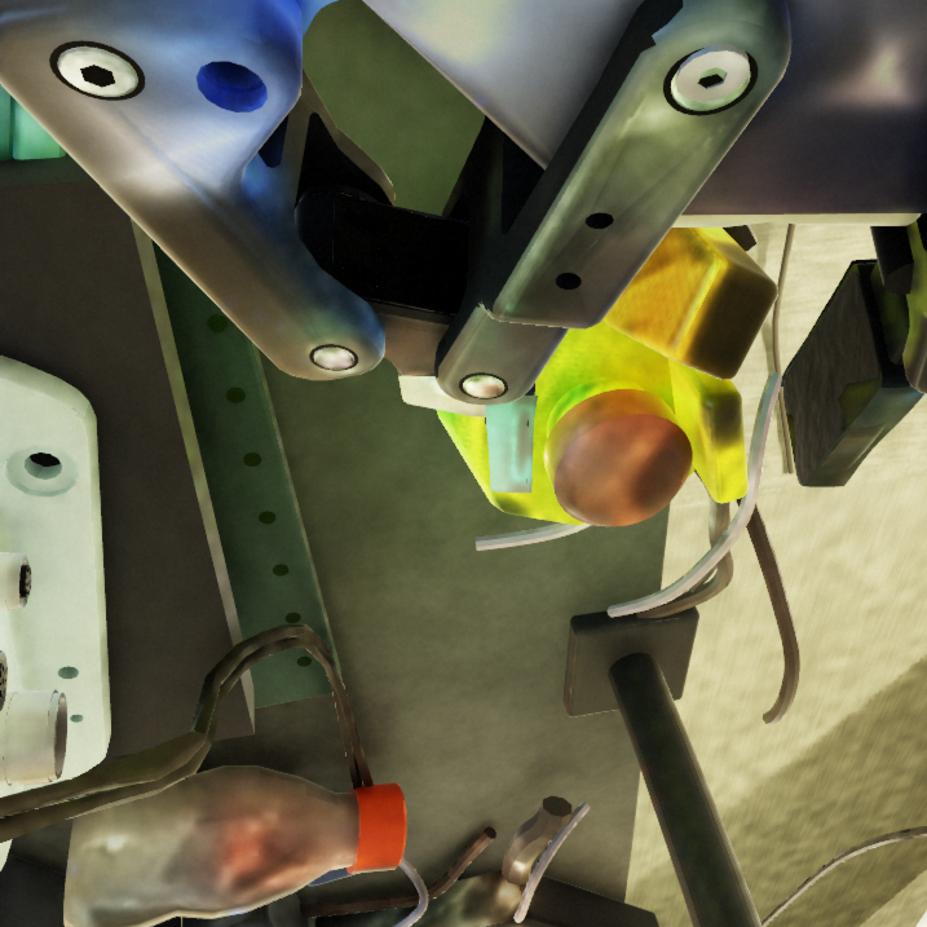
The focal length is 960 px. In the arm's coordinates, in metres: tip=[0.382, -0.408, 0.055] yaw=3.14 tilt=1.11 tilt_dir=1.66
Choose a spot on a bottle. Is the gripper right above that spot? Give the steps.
Bottle: pixel (114, 855)
Going straight down, the gripper lands at: (496, 138)
Error right in the picture ≈ -0.161 m
Error up in the picture ≈ -0.251 m
Picture right, in the arm's axes = (cos(yaw), sin(yaw)) = (cos(3.14), sin(3.14)) = (-1.000, 0.002)
Picture up, in the arm's axes = (-sin(yaw), cos(yaw)) = (-0.002, -1.000)
Move = error right × picture right + error up × picture up = -0.161 × (-1.000, 0.002) + (-0.251) × (-0.002, -1.000) = (0.162, 0.251) m
New position = tip + move = (0.382, -0.408) + (0.162, 0.251) = (0.544, -0.157) m
Length of the move = √(0.162² + 0.251²) = 0.299 m
Lined up (within 0.02 m)? 0.299 ≥ 0.02, so no
